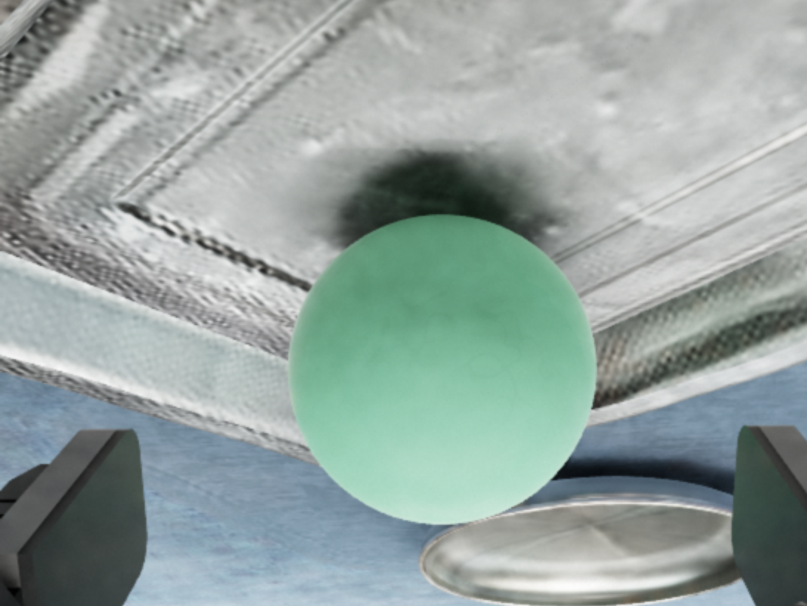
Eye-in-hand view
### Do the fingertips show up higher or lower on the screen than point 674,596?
higher

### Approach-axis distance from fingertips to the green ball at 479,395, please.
3.1 cm

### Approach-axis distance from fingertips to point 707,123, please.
5.6 cm

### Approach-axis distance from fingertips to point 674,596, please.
25.0 cm

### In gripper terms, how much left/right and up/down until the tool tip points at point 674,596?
9.5 cm right; 17.7 cm down

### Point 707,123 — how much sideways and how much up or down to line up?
5.0 cm right; 4.5 cm up

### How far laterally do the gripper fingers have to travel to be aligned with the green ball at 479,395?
0.6 cm right

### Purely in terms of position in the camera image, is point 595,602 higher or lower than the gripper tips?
lower

